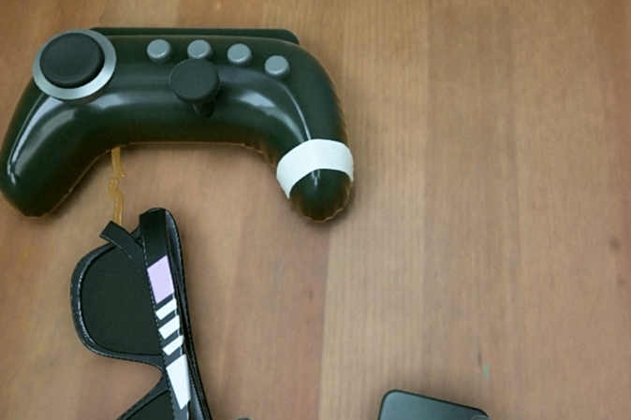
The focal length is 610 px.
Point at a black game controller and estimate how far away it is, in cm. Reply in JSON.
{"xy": [91, 102], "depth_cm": 27.0}
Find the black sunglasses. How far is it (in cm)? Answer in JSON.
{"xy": [129, 291], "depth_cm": 26.9}
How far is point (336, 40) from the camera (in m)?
0.315
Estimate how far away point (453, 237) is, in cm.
28.1
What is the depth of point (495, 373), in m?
0.261
